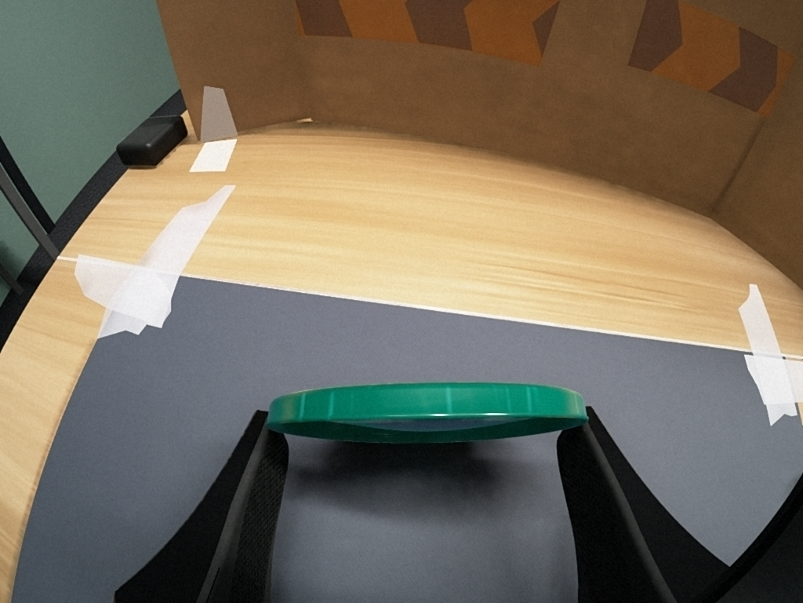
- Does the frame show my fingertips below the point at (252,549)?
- No.
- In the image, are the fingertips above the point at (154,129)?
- No.
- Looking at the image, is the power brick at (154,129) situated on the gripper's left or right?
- Left.
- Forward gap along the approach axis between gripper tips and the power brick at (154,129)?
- Approx. 0.228 metres.
